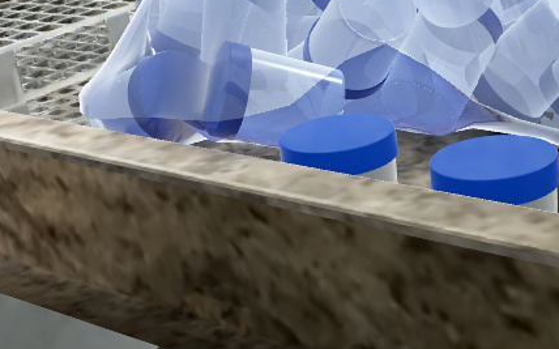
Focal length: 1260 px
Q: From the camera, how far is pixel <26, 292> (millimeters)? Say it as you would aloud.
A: Five hundred thirty-two millimetres
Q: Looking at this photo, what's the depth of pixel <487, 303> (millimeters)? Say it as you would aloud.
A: Three hundred seventy-five millimetres
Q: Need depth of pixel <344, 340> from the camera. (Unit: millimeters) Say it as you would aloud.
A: Four hundred twenty-eight millimetres
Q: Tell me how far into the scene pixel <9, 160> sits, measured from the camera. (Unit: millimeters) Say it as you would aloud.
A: Five hundred thirty-seven millimetres
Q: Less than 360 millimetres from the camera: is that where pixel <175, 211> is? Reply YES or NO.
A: NO
